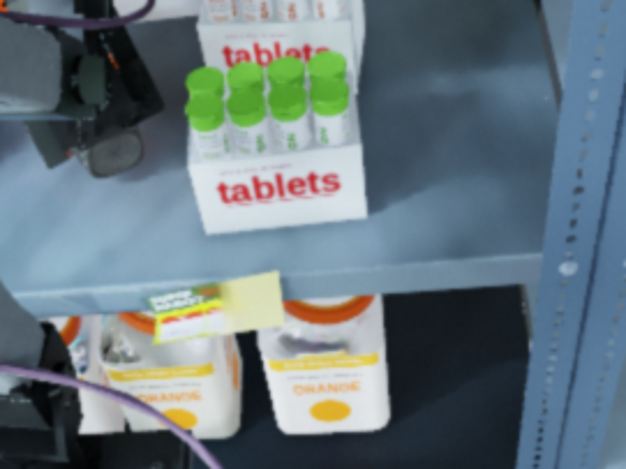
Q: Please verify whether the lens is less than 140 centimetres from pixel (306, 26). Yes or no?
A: yes
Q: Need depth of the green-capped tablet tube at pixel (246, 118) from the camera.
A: Somewhere near 86.2 centimetres.
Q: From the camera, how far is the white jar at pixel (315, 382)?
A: I'd say 115.9 centimetres.
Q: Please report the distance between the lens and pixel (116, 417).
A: Approximately 123.6 centimetres.
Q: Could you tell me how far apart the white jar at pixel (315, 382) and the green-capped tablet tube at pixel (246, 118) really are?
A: I'd say 39.7 centimetres.
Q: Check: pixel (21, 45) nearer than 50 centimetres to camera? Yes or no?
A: no
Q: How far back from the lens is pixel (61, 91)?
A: It's 72.1 centimetres away.
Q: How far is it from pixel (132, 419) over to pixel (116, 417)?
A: Roughly 3.1 centimetres in a straight line.
